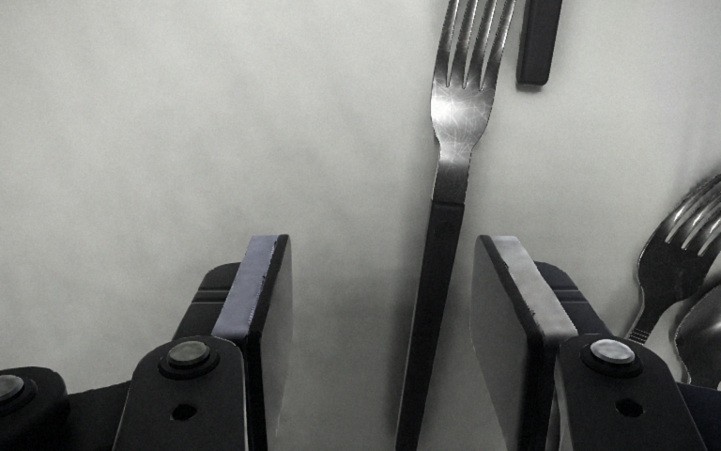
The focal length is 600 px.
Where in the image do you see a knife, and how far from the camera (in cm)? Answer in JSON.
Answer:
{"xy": [535, 44], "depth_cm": 18.3}

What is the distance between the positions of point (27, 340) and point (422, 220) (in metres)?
0.164

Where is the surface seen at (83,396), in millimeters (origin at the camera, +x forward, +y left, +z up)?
(71, 33, -20)

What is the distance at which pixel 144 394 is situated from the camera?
0.063 m

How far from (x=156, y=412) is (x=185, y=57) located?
0.526ft

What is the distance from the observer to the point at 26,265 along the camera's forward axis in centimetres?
22.6

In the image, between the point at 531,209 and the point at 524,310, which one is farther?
the point at 531,209

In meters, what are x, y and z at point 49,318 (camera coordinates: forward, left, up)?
(0.234, 0.122, -0.037)

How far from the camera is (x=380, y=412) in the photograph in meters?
0.246

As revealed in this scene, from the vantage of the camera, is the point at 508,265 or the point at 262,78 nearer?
the point at 508,265

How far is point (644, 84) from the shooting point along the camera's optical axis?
0.647 feet

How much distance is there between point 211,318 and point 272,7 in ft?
0.437

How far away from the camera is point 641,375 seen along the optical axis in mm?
67

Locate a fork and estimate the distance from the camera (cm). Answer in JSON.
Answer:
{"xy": [461, 116], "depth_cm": 19.9}

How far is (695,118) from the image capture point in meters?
0.201

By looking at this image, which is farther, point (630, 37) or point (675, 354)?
point (675, 354)

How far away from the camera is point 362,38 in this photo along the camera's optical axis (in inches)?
7.64

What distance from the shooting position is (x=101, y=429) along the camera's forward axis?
6.5 centimetres

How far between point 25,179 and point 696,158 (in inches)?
9.28
